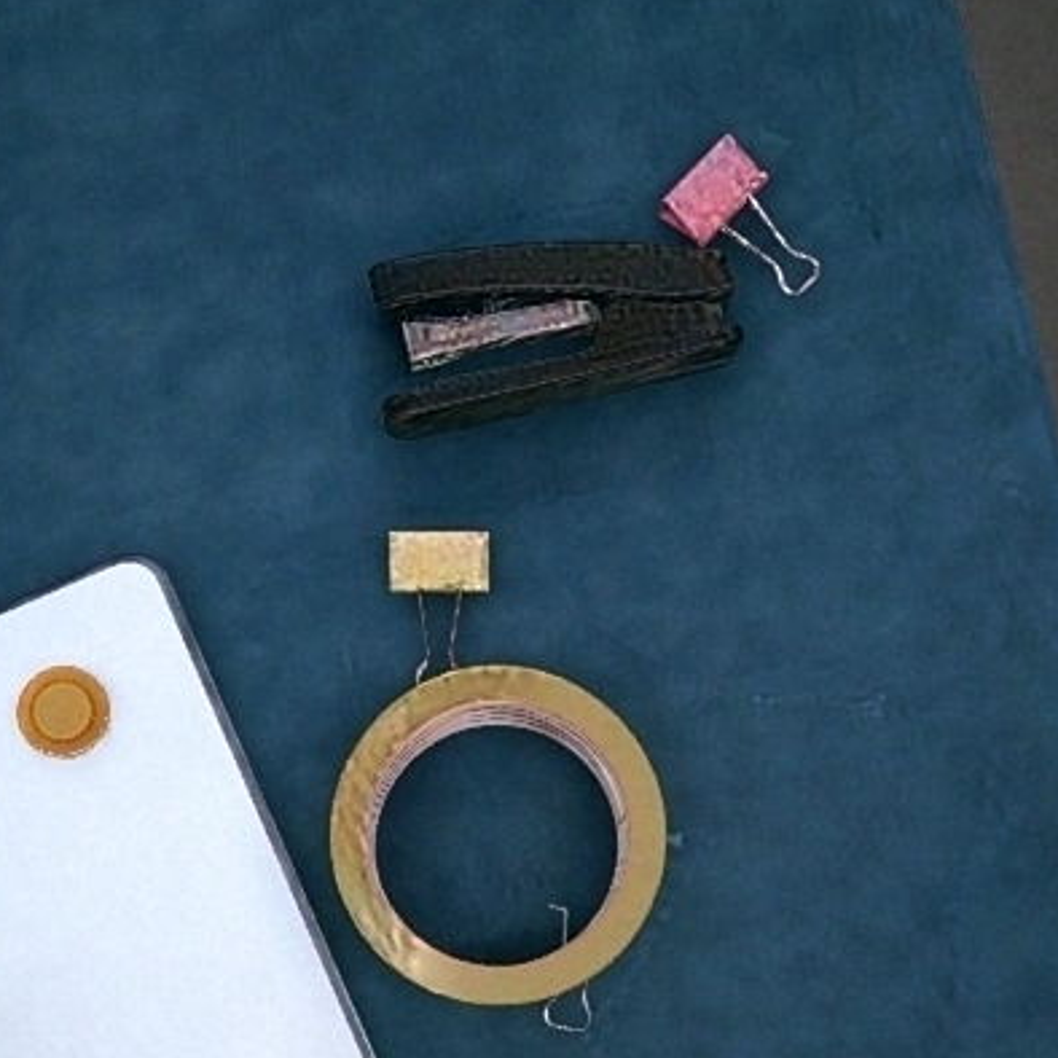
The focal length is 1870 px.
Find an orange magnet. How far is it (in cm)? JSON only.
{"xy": [71, 702], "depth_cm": 59.6}
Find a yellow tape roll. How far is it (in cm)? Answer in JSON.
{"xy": [597, 943], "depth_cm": 54.2}
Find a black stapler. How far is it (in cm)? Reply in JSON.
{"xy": [498, 285], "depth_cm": 60.1}
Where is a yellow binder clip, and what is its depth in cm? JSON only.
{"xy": [422, 557], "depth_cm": 60.4}
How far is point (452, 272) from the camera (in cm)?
60.2
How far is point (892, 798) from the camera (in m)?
0.60
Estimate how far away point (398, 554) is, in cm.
60.4
